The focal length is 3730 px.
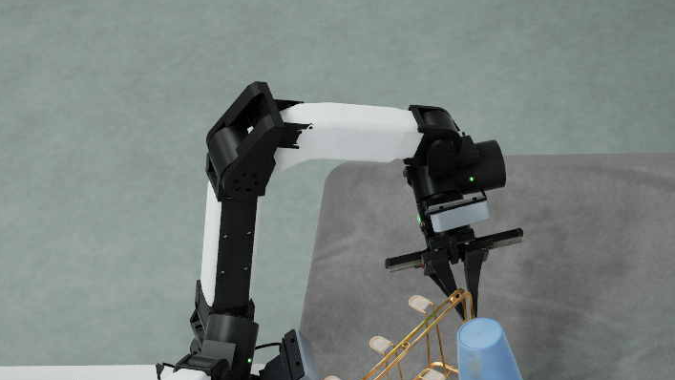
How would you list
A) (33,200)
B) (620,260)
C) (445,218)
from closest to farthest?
(445,218), (620,260), (33,200)

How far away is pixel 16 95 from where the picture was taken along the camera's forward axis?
6.346 m

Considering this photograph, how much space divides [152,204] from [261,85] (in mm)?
1637

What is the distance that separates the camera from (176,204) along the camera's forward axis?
6.101 metres

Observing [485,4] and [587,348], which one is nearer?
[587,348]

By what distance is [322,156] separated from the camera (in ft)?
14.826

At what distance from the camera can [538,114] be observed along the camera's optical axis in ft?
20.125

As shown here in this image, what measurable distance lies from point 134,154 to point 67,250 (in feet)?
0.772

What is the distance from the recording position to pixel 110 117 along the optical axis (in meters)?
6.273

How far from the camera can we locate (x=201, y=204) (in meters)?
6.092

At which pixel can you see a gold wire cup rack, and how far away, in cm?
(385, 344), 455.9 cm

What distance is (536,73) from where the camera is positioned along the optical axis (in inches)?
244.25

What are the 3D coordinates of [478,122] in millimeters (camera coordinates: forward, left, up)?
(6140, -233, 111)

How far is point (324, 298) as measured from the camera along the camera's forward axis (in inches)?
190.94

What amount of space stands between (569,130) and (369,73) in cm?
37.7

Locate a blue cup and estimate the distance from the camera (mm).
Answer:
[490,360], 4535 mm

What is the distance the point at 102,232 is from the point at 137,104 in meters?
0.302

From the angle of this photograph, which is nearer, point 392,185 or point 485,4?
point 392,185

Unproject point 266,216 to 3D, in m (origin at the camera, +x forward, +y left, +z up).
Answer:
(6.052, 0.115, -0.043)
